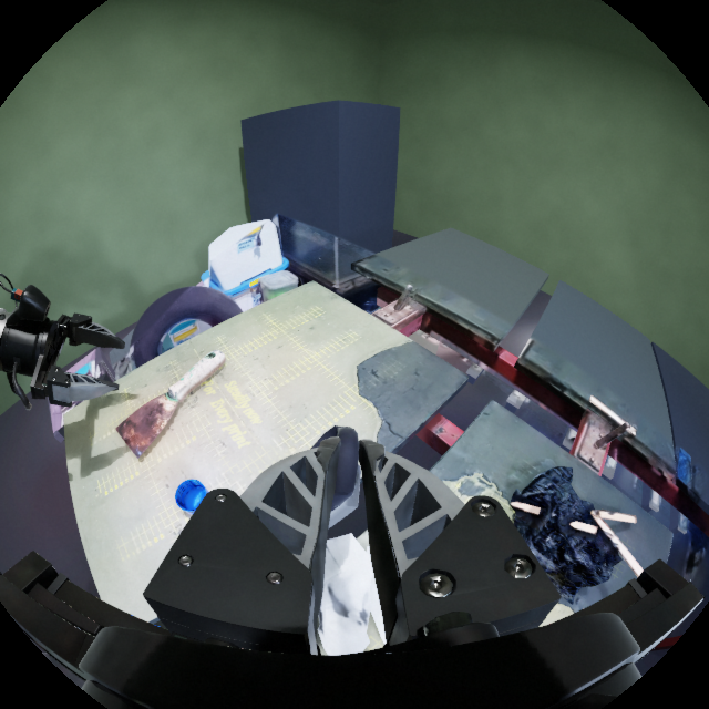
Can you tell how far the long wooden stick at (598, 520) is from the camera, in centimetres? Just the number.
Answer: 20.8
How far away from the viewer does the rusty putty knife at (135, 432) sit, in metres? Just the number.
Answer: 0.337
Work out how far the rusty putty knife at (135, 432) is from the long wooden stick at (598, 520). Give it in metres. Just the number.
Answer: 0.595
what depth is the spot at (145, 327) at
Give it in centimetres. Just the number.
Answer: 120.5
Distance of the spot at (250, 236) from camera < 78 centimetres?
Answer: Nope
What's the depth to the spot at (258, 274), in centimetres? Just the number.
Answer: 162.4
